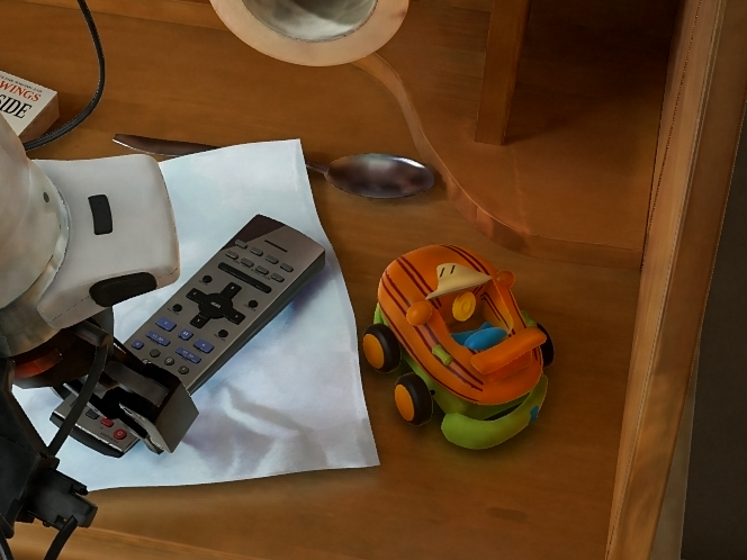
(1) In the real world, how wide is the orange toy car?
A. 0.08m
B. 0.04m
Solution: A.
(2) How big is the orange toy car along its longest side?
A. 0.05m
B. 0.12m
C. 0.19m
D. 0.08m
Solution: B.
